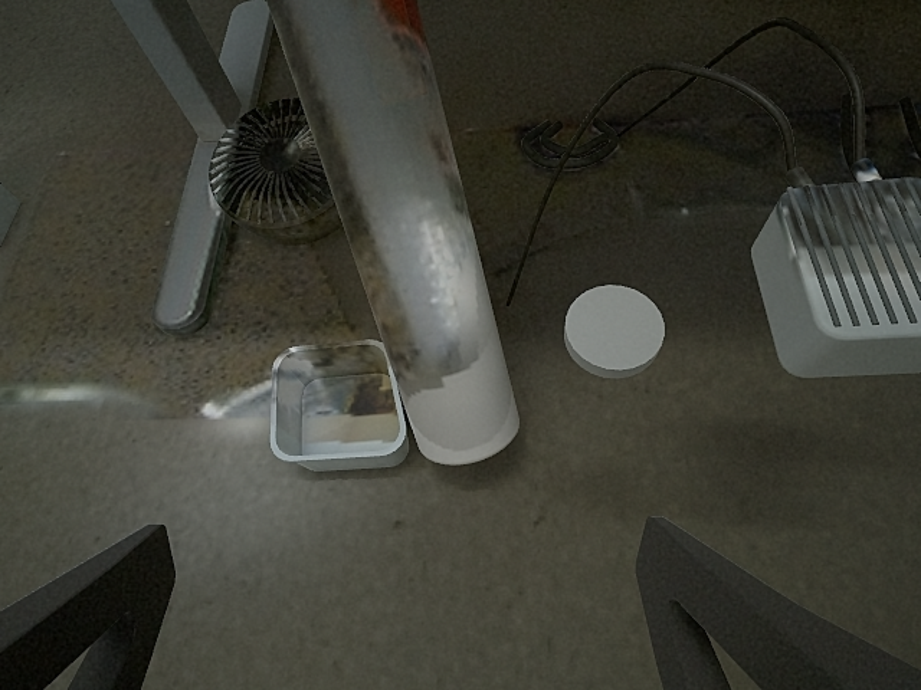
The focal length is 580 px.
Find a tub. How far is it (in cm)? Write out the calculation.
Location: (357, 391)
Opposite edges: (330, 343), (342, 469)
Span in pixels = sqrt((342 - 330)**2 + (469 - 343)**2) = 127 px
Real span ~ 14.0 cm
Depth = focal length * real span / span in pixels = 580 * 14.0 / 127 = 63.9 cm
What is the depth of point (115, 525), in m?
0.644
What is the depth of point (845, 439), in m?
0.610
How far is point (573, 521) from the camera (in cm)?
59.9
